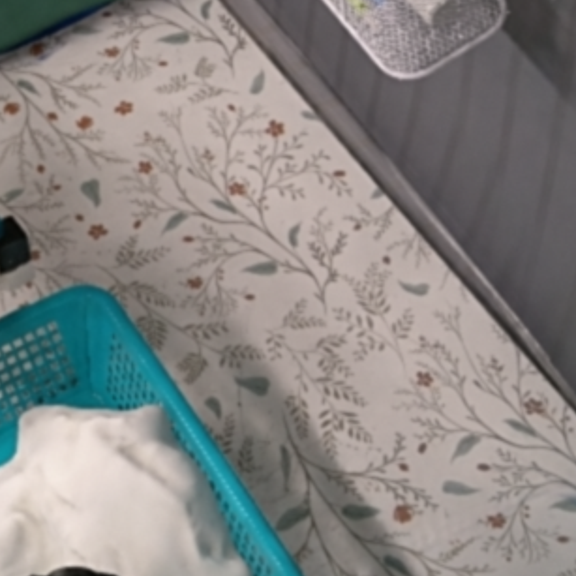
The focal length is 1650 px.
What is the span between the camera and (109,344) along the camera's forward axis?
1.346 meters

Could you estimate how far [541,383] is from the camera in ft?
4.580

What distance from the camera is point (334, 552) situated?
1317mm

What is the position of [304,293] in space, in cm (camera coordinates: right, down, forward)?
(1.5, 0.5, 145.7)

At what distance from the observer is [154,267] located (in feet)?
4.853

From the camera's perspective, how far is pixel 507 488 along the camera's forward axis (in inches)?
52.86

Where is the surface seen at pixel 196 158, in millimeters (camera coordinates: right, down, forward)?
(-86, -119, 1545)

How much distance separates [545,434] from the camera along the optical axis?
1.369 meters

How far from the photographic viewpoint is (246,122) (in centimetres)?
156.5

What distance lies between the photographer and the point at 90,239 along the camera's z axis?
1.500 meters

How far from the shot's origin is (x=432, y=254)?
1.473 m

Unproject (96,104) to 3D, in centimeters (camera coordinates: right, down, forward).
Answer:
(-18.3, -17.5, 158.7)
